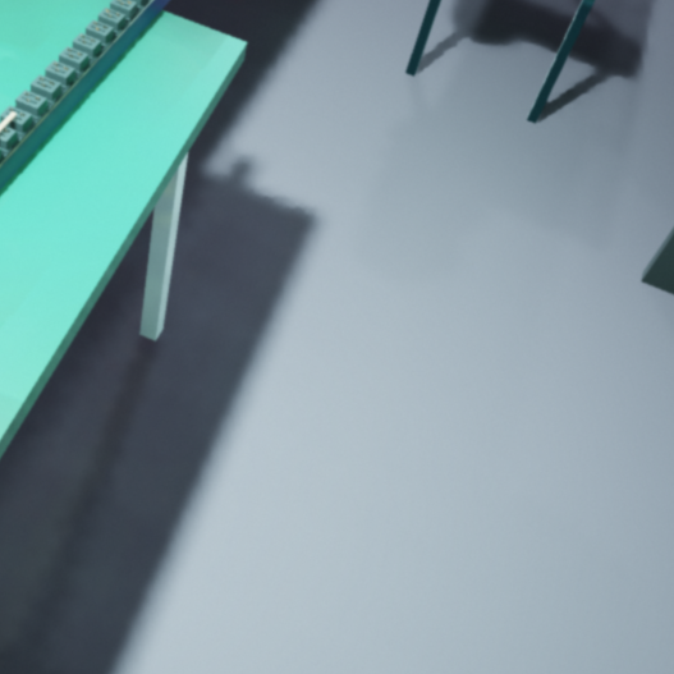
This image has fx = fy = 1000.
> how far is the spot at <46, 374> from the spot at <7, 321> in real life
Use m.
0.09
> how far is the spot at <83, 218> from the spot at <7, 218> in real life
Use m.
0.11
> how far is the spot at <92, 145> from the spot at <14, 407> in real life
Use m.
0.49
